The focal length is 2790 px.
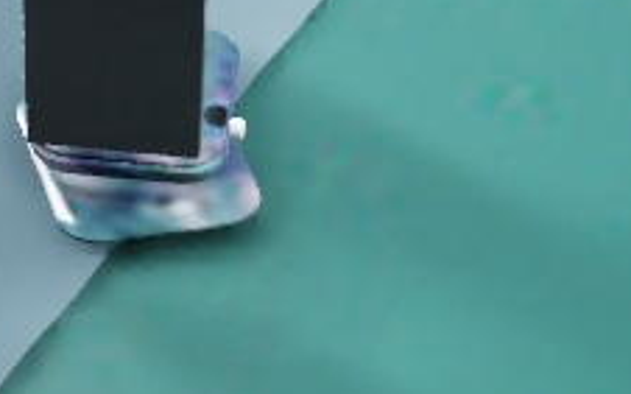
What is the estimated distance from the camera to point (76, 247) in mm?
495

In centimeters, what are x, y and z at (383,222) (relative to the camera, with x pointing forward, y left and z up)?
(51.0, -1.3, -0.5)

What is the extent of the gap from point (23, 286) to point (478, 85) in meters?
0.11

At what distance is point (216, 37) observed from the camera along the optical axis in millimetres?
533

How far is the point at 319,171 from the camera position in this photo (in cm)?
52.0

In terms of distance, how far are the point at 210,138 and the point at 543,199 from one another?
0.06 m

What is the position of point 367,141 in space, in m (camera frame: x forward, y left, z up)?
(0.528, -0.010, 0.011)

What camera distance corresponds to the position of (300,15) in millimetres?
557

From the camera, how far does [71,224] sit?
0.50 metres

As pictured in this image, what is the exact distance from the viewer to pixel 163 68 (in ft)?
1.55

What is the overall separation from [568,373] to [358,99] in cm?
8.4

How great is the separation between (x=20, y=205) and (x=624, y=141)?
0.12 m

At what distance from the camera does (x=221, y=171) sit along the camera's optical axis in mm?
511

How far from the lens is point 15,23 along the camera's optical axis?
547 millimetres
